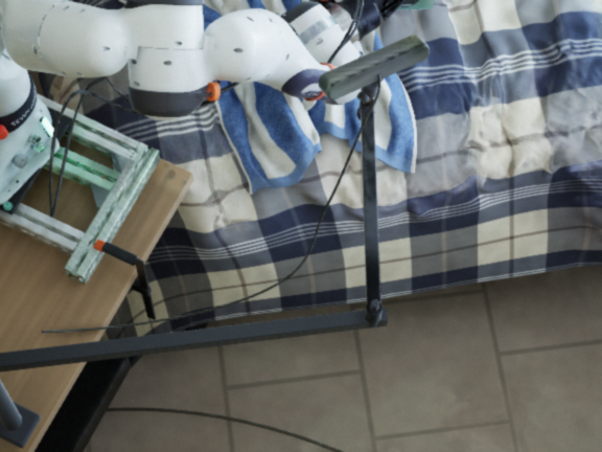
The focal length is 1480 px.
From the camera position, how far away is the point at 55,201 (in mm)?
2514

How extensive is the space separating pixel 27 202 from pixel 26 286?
0.157 m

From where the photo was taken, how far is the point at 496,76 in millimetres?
2772

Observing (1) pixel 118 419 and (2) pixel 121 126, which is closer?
(2) pixel 121 126

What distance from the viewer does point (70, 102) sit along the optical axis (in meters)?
2.846

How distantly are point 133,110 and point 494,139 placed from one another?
2.624 ft

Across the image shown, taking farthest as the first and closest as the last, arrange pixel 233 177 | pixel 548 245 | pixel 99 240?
1. pixel 548 245
2. pixel 233 177
3. pixel 99 240

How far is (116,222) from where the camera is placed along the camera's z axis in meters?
2.538

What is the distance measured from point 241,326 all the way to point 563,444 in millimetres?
1252

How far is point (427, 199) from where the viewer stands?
2777 millimetres

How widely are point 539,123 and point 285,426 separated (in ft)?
2.936

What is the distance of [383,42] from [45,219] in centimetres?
72.5

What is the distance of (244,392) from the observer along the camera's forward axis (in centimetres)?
321.9

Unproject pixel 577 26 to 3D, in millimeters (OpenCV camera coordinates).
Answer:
(524, -378, 2797)

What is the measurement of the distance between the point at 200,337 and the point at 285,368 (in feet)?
3.621

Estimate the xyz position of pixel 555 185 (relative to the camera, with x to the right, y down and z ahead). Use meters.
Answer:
(0.484, -0.077, 2.805)

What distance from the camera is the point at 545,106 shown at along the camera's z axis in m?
2.766

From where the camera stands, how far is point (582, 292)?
3.331 metres

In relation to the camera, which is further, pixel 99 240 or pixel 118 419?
pixel 118 419

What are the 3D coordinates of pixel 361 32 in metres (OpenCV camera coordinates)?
(0.106, -0.339, 2.598)

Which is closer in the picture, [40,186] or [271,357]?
[40,186]

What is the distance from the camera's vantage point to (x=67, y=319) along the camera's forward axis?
2502mm

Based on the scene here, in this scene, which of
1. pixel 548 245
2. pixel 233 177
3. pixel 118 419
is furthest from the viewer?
pixel 118 419
